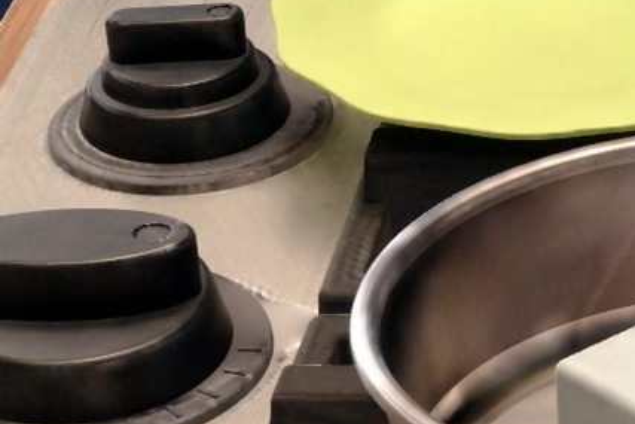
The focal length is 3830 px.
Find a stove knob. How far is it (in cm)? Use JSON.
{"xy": [173, 70], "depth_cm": 64.9}
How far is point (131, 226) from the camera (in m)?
0.586
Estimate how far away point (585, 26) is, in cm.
63.1
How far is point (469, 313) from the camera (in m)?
0.532
